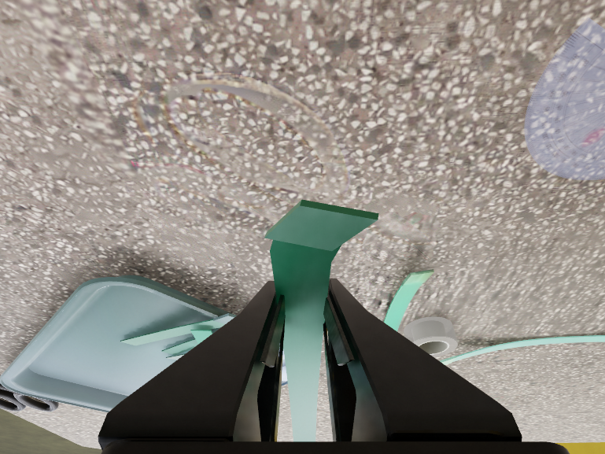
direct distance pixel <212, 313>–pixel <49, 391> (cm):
26.9
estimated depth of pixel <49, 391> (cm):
38.8
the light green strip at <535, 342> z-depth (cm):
33.6
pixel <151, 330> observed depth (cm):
31.7
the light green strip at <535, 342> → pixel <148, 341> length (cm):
34.9
